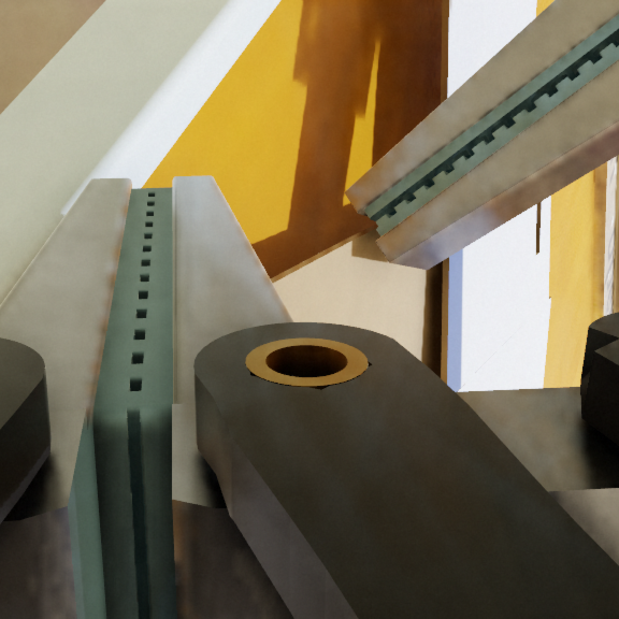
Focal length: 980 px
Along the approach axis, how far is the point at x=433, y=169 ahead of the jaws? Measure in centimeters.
5.8 centimeters

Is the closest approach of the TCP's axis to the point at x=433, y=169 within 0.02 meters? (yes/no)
no

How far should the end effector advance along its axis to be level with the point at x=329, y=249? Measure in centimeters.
5.4 centimeters

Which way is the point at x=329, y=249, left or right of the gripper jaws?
right

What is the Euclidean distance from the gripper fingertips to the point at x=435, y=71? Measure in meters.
0.150 meters

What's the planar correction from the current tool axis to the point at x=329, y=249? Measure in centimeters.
right: 2.9 centimeters, down: 1.3 centimeters

